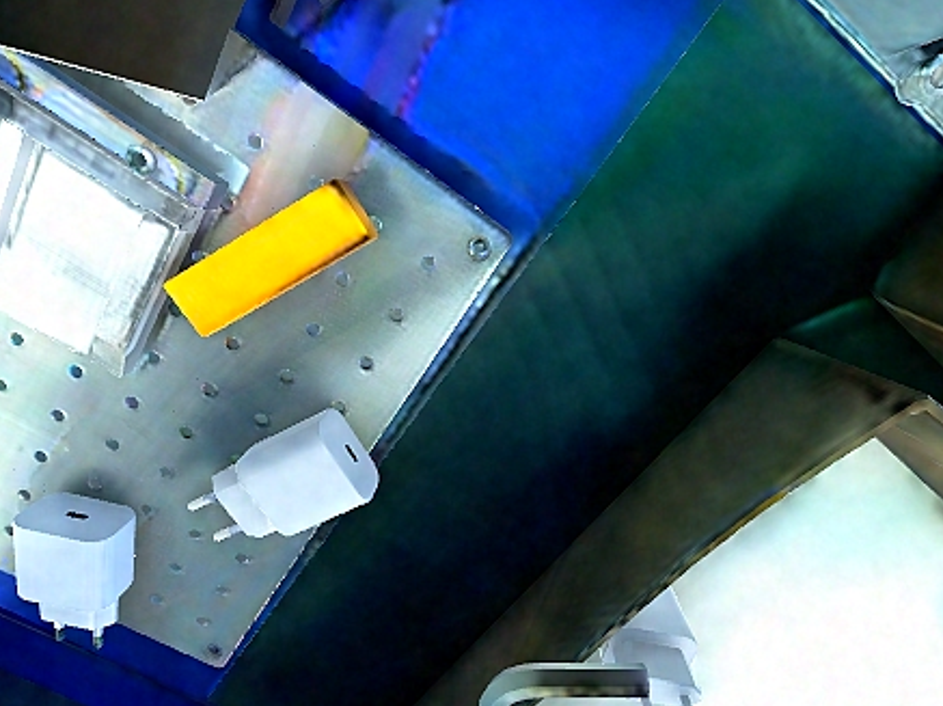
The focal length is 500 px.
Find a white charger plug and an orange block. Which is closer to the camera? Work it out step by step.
White charger plug: pixel (288, 489), depth ~ 20.5 cm
Orange block: pixel (331, 238), depth ~ 18.3 cm
Comparison: 18.3 < 20.5
Closer to the camera: orange block
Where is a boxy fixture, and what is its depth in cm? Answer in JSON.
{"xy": [55, 186], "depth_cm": 18.3}
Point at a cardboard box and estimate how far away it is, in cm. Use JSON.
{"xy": [726, 445], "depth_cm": 20.1}
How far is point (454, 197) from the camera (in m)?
0.191
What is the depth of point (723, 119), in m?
0.190
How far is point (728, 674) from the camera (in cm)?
28.0
